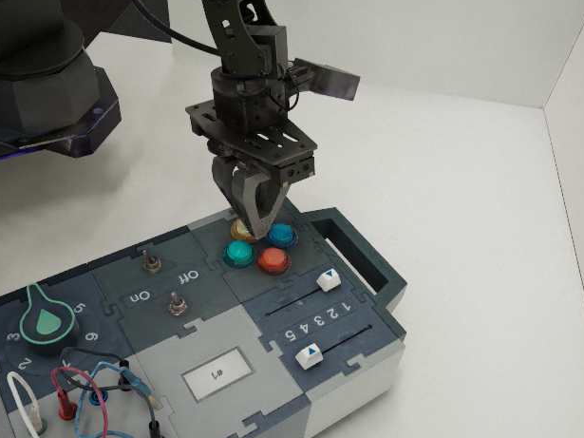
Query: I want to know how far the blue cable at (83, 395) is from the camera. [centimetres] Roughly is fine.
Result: 42 cm
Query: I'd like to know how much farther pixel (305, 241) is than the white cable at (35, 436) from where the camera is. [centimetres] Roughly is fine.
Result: 23 cm
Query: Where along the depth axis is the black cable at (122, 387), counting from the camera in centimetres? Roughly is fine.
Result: 39 cm
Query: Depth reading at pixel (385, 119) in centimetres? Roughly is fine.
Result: 88 cm
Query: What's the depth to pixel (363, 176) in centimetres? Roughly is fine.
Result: 79 cm
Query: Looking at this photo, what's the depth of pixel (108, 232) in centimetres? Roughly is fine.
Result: 68 cm
